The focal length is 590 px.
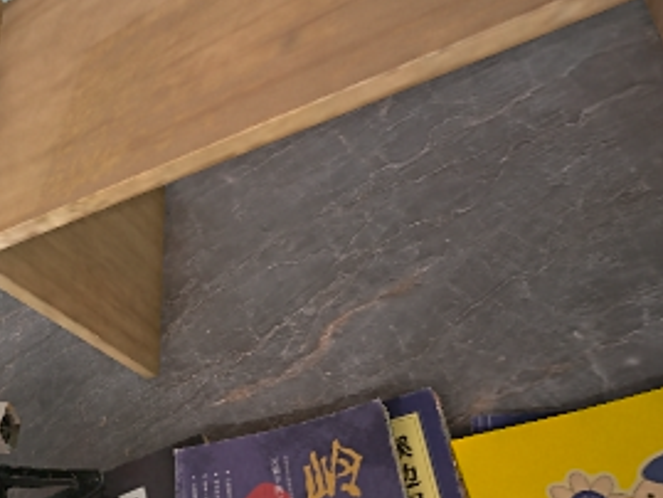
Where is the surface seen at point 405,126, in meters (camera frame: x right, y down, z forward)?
(0.045, -0.085, 0.519)

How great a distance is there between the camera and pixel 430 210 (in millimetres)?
471

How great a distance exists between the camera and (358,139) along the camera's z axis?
0.528 meters

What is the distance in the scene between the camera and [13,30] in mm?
381

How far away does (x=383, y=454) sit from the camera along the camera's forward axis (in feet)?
1.134

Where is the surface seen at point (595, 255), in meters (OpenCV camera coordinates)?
(0.147, 0.013, 0.420)

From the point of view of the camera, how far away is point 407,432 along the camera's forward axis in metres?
0.371

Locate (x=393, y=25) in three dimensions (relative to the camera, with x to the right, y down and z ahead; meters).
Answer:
(0.017, -0.080, 0.262)

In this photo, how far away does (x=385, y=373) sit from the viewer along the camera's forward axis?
413mm

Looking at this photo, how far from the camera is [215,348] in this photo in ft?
1.516

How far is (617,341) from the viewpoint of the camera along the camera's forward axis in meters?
0.388

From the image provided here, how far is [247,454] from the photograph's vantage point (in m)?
0.370
